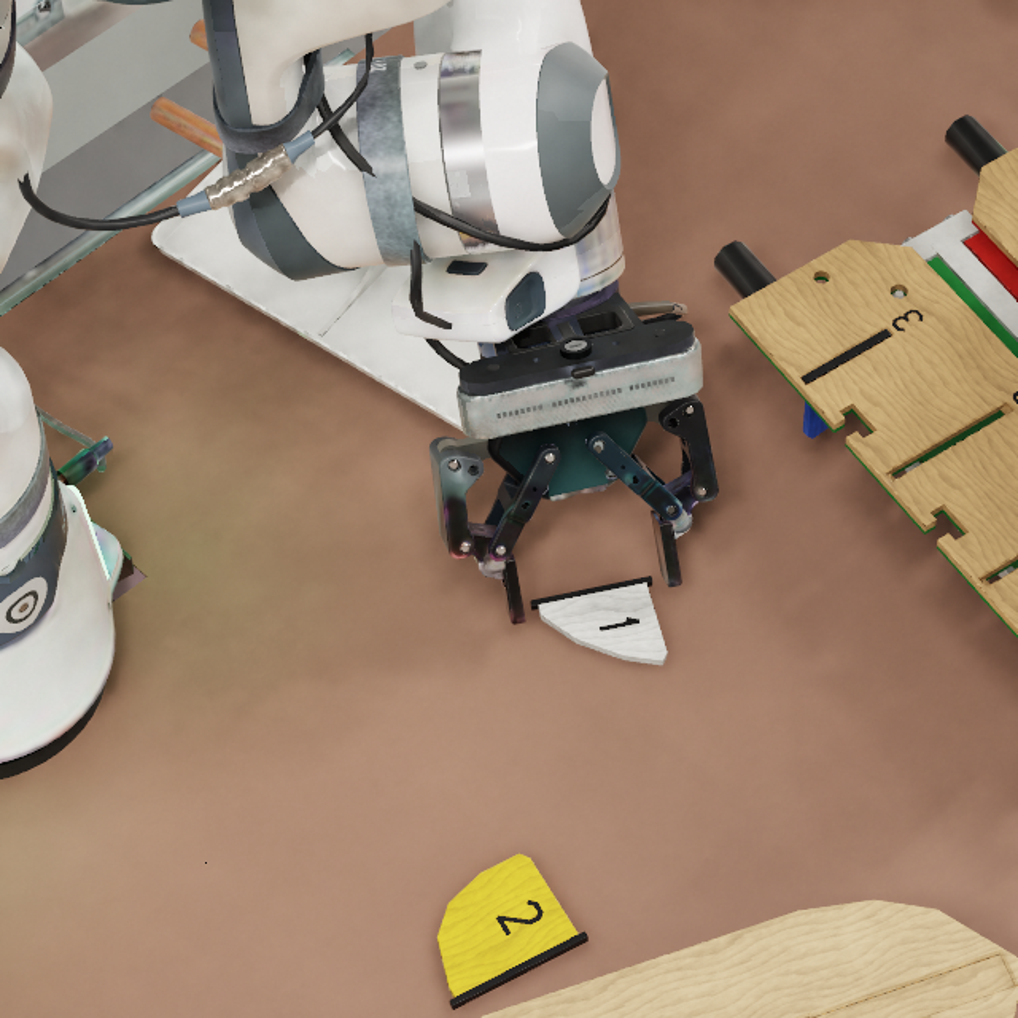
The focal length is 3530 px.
To grasp the yellow slab located at (x=509, y=936), what opening width is needed?
7 centimeters

Distance of the white fin-shaped panel located at (x=589, y=614) relative to the yellow slab located at (x=509, y=936)?
19 centimeters

